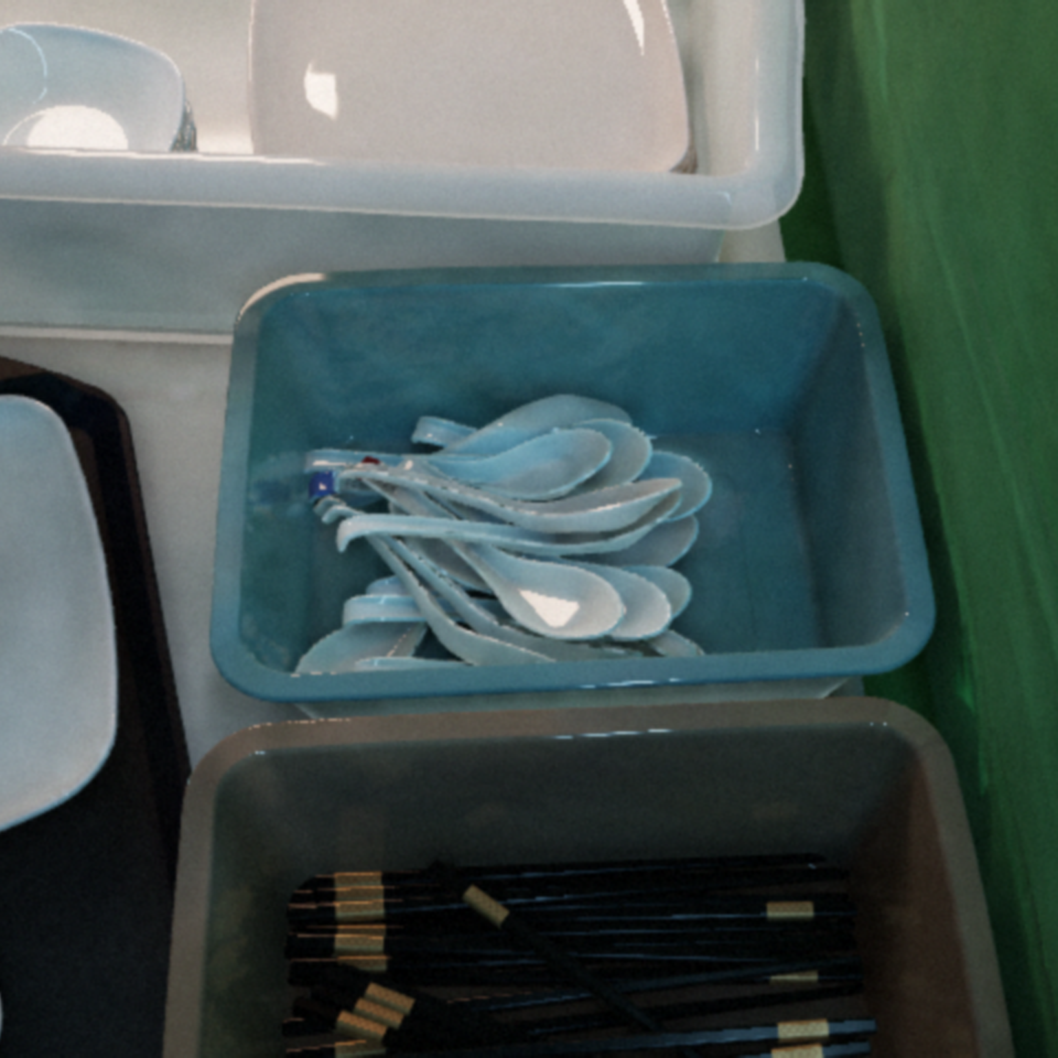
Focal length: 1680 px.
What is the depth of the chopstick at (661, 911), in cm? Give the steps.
True span ~ 13.8 cm
Opposite edges: (531, 911), (857, 911)
Span in pixels = 857 - 531 = 326 px
Distance = focal length * true span / span in pixels = 1680 * 13.8 / 326 = 71.1 cm
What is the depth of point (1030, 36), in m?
0.606
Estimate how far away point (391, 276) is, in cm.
79.7
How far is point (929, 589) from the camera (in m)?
0.711
